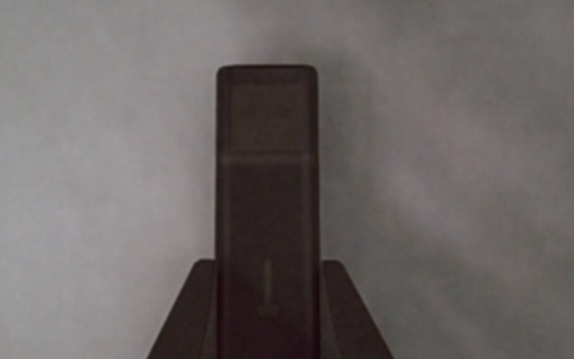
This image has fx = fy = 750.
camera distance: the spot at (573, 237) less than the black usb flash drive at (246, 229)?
Nope.
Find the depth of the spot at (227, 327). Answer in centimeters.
12.3 cm or so.
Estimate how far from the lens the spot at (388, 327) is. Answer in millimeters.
168 mm, roughly.
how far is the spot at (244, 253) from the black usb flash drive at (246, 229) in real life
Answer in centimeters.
0.4 cm or so.
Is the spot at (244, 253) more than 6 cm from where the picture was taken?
Yep.
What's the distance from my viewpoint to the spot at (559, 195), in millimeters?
Around 171 mm.
